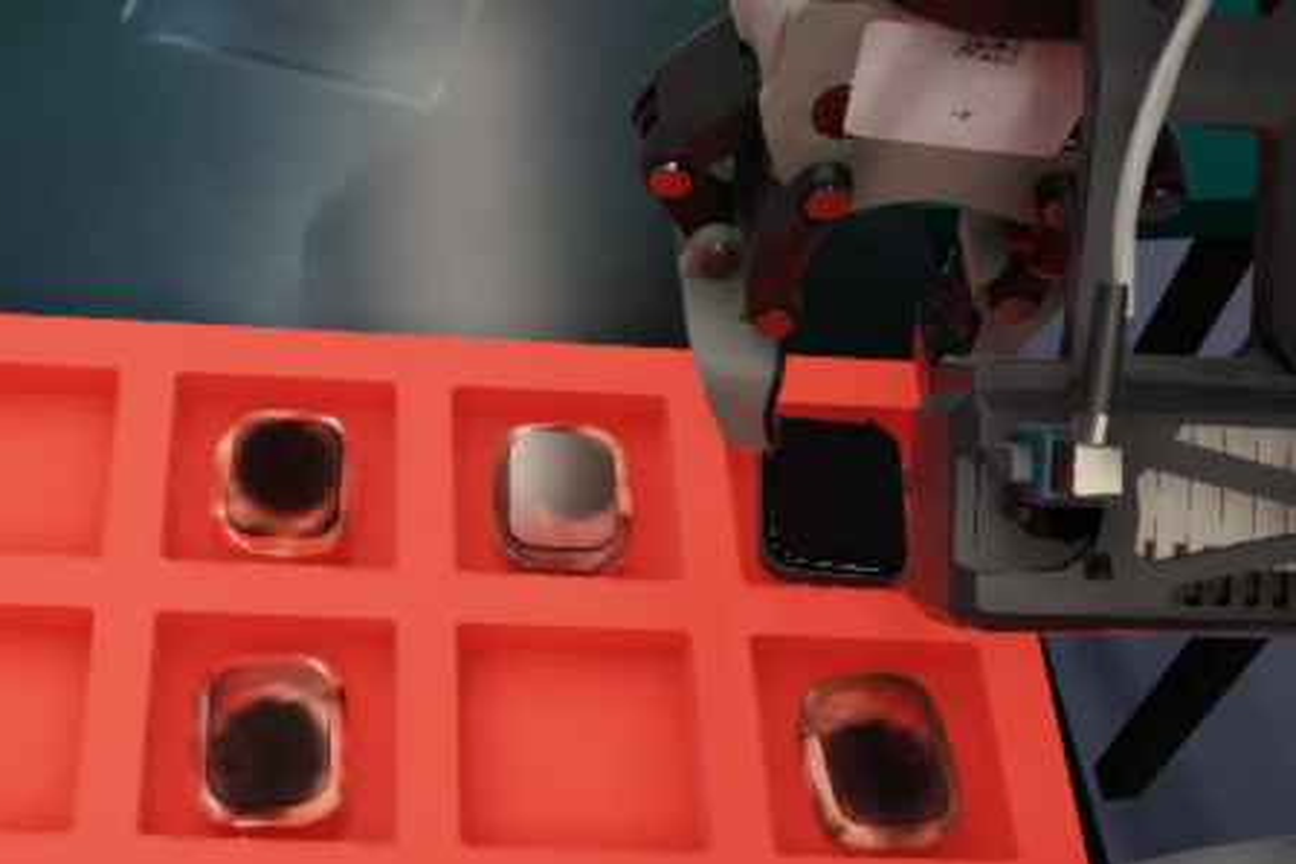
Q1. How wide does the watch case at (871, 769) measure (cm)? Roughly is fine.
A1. 3 cm

